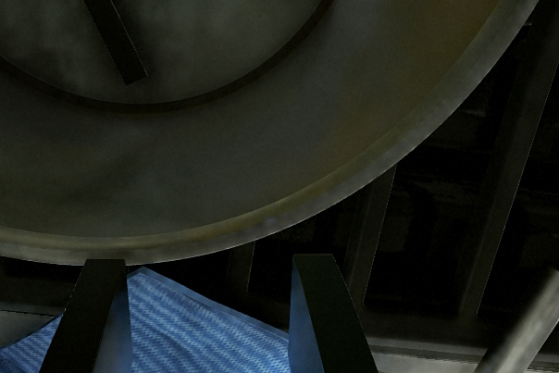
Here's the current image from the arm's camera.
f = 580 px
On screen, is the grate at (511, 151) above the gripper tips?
yes
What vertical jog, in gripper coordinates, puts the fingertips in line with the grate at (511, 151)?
down by 1.2 centimetres
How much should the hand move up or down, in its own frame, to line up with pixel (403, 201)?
down by 4.8 centimetres
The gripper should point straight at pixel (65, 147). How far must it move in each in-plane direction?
left by 4.5 centimetres, then up by 0.5 centimetres
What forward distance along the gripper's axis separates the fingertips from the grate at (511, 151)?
13.0 centimetres
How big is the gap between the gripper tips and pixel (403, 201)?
19.2 centimetres
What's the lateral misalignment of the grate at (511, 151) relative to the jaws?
right by 11.5 centimetres
